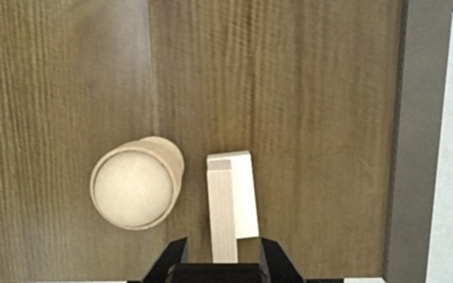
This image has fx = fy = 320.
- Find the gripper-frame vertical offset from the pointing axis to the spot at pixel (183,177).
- up by 0.7 inches
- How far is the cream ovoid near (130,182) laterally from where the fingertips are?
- left by 1.8 inches
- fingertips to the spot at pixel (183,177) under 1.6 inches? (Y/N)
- N
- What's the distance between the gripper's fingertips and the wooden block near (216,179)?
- 1.9 inches
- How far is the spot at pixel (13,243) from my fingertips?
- 7.1 inches
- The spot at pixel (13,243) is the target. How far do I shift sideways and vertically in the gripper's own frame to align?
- left by 6.2 inches and down by 1.3 inches
